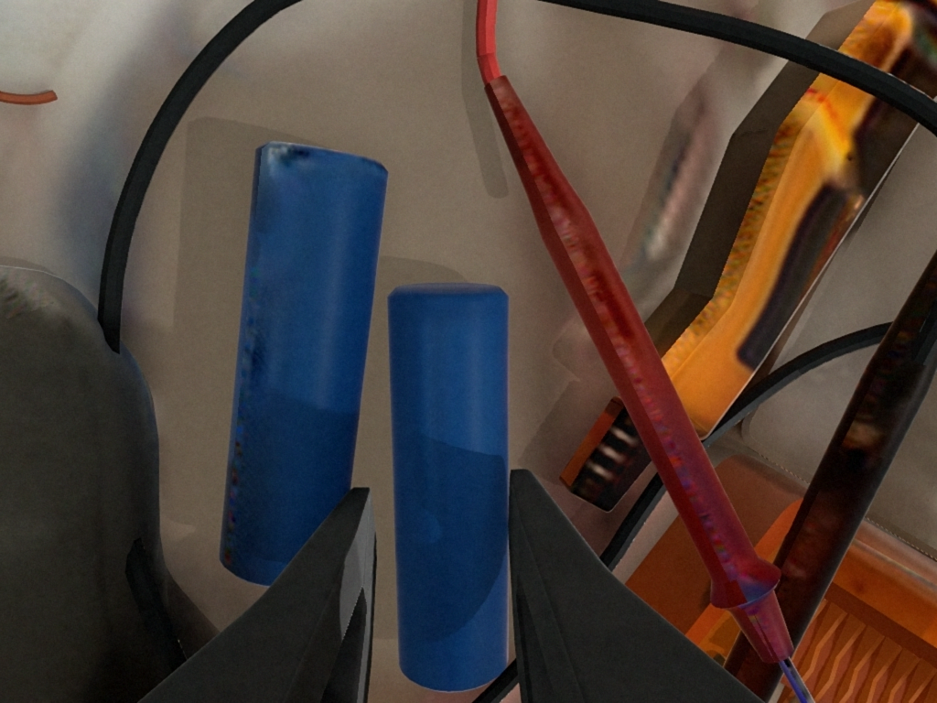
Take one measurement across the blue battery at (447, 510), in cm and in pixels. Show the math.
True size ≈ 6.4 cm
Edge pixels: (447, 283), (447, 692)
Apparent size = 692 - 283 = 409 px
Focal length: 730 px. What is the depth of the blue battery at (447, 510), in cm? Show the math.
Distance = focal length · true size / apparent size = 730 · 6.4 / 409 = 11.4 cm
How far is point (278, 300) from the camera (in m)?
0.098
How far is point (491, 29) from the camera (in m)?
0.110
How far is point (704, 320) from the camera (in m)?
0.114
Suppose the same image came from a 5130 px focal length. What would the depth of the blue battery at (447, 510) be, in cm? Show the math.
Distance = focal length · true size / apparent size = 5130 · 6.4 / 409 = 80.3 cm
